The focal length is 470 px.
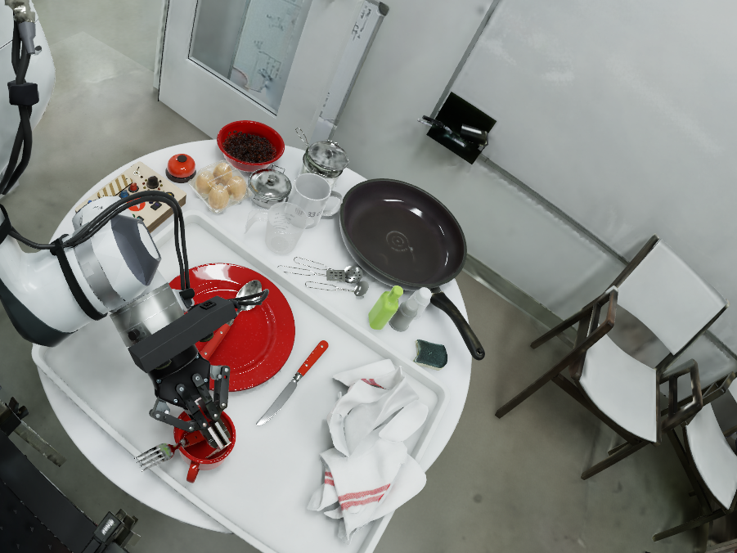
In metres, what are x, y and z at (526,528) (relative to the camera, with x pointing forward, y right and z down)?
(1.552, 0.597, 0.956)

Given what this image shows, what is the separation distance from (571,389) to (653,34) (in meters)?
1.266

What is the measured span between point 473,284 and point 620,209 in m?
0.785

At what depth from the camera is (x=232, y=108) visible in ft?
6.353

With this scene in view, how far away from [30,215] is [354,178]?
4.478ft

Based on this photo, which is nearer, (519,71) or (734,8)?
(734,8)

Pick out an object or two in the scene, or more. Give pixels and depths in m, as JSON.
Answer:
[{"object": "frying pan", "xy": [393, 251], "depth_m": 1.080}, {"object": "white towel", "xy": [370, 411], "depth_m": 0.736}, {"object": "green bottle", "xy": [379, 321], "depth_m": 0.917}, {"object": "chair", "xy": [710, 471], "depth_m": 1.482}, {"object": "knife", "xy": [282, 397], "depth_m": 0.787}, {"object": "striped towel", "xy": [375, 461], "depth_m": 0.747}]

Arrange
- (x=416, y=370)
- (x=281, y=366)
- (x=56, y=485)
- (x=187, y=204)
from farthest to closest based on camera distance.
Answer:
(x=56, y=485)
(x=187, y=204)
(x=416, y=370)
(x=281, y=366)

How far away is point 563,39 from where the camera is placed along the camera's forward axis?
53.15 inches

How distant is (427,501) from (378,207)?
1028 millimetres

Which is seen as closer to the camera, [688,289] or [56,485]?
[56,485]

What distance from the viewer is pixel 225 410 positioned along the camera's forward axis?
2.431 ft

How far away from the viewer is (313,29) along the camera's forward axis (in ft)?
4.962

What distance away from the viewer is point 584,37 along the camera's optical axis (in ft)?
4.301

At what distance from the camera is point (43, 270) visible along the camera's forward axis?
0.400 metres

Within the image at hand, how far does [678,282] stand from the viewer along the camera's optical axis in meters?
1.582

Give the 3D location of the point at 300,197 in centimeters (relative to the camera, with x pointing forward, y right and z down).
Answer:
(95.9, -14.0, -16.2)

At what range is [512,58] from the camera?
1.478m
